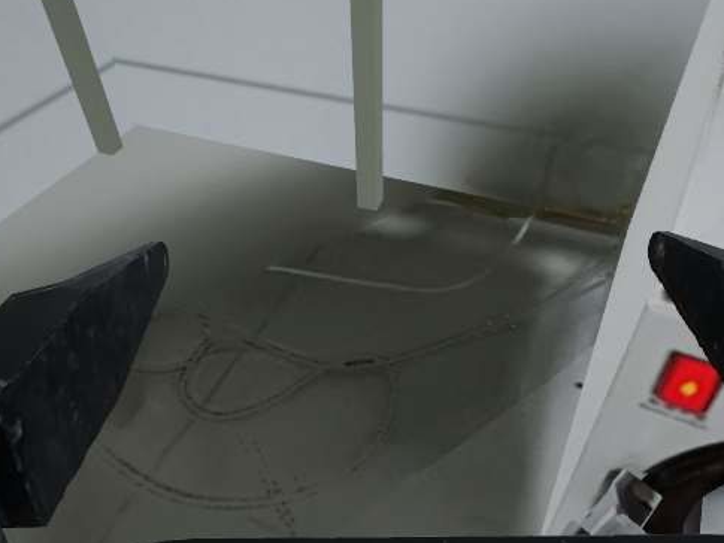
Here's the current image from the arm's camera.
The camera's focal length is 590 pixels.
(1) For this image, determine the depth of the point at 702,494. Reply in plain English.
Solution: The distance from the camera to the point at 702,494 is 30.4 cm.
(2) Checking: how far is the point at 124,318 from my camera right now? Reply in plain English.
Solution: Judging by eye, the point at 124,318 is 10.3 cm from the camera.
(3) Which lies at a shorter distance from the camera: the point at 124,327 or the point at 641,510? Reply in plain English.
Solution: The nearer to the camera, of the point at 124,327 and the point at 641,510, is the point at 124,327.
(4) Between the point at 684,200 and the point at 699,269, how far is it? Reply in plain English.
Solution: The point at 684,200 lies at a distance from the point at 699,269 of about 15.4 cm.
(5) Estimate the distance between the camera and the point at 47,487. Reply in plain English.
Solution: The point at 47,487 appears at a camera distance of 7.7 cm.
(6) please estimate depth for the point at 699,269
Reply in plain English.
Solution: The point at 699,269 appears at a camera distance of 10.5 cm.
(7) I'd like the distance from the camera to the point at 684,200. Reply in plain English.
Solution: The z-distance from the camera to the point at 684,200 is 23.9 cm.
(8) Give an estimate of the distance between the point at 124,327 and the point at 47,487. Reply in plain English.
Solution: Between the point at 124,327 and the point at 47,487, the distance is 3.1 cm.
